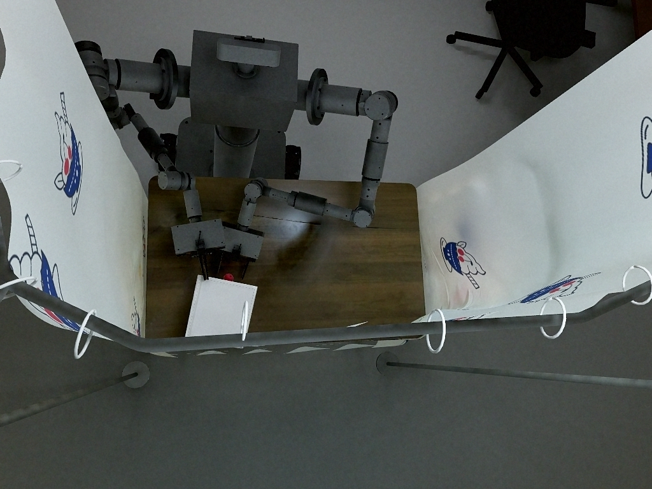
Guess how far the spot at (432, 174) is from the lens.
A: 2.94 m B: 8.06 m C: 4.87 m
A
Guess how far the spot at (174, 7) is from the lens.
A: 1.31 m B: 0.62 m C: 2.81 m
C
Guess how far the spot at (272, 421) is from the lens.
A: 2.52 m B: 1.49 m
A
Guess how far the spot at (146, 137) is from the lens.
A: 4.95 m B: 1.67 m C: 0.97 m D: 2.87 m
B
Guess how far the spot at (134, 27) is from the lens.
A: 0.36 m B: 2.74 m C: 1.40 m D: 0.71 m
B
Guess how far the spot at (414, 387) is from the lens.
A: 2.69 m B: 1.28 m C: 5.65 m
A
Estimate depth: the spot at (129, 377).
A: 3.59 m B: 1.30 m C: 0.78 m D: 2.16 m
D
